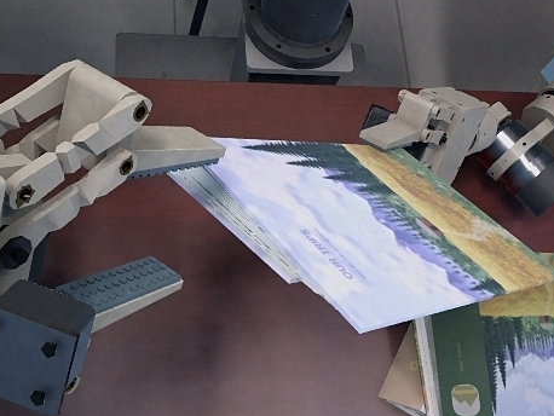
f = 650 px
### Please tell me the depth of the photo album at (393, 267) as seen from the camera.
Looks like 301 millimetres.

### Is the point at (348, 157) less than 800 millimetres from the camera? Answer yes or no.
yes

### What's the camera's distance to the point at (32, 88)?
Estimated at 201 millimetres.

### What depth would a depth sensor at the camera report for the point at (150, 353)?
Maybe 625 millimetres.

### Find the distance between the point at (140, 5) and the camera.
Its depth is about 1654 millimetres.

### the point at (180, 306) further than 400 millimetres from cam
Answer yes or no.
yes

